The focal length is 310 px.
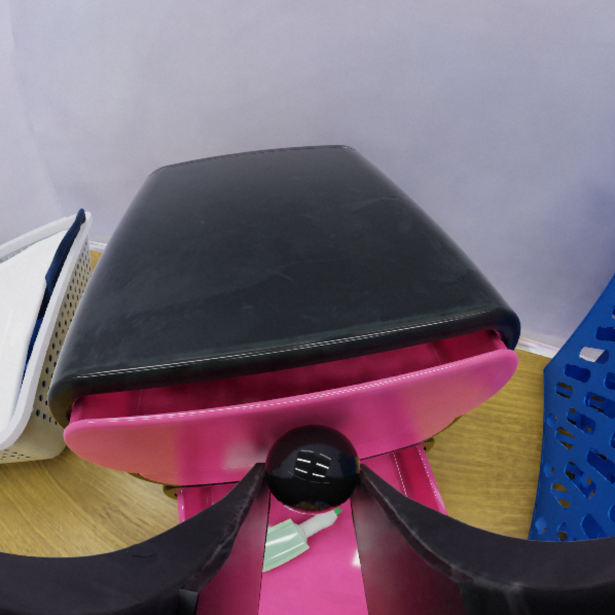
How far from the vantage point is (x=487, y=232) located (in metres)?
0.275

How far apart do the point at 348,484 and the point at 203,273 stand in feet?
0.280

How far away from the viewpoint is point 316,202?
146 millimetres

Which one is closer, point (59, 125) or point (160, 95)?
point (160, 95)

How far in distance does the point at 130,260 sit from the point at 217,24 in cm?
27.1

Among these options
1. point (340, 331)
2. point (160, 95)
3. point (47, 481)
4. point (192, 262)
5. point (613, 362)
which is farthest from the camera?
point (160, 95)

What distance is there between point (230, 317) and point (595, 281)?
38.9 centimetres

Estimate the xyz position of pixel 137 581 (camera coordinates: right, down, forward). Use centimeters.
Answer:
(-2.1, 3.4, 2.3)

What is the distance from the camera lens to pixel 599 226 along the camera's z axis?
0.695 ft

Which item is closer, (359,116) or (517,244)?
(359,116)

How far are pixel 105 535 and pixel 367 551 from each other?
0.241 metres

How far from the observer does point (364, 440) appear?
0.380 feet

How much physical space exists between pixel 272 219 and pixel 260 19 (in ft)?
0.767

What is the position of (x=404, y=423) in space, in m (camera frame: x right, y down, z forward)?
(0.038, 0.045, 0.112)

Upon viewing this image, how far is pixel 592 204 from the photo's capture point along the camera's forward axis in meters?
0.202

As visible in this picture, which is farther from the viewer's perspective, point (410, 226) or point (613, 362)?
point (613, 362)

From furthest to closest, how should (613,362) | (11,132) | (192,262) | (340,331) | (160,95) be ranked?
(11,132) > (160,95) > (613,362) > (192,262) > (340,331)

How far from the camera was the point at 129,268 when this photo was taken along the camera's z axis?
111 millimetres

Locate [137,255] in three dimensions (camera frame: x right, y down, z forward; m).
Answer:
(-0.072, -0.022, 0.117)

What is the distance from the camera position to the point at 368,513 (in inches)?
2.86

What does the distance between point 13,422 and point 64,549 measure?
0.440 ft

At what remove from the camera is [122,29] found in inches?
8.37

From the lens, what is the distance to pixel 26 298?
0.212 metres
